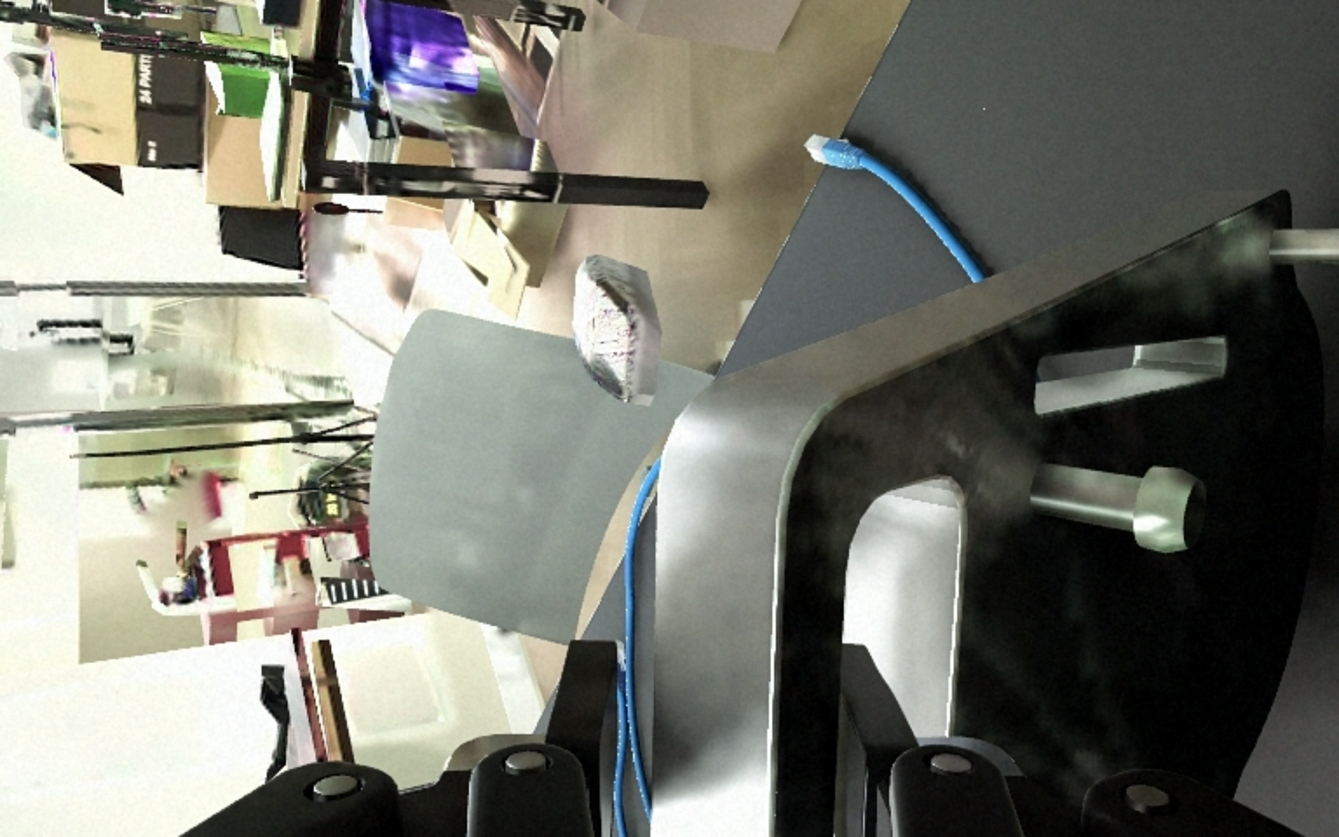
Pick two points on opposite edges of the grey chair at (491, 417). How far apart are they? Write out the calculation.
Physical size: about 30.2 cm
Edge pixels: (392, 364), (625, 489)
Size in pixels = sqrt((625 - 392)^2 + (489 - 364)^2) = 264 px
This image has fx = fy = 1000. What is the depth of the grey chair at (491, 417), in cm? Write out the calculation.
Depth = focal length * physical size / size in pixels = 1000 * 30.2 / 264 = 114.4 cm
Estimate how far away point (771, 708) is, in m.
0.118
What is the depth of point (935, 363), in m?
0.134
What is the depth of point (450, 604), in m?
1.249
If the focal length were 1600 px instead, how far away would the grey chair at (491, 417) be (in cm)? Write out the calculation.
Depth = focal length * physical size / size in pixels = 1600 * 30.2 / 264 = 183.0 cm
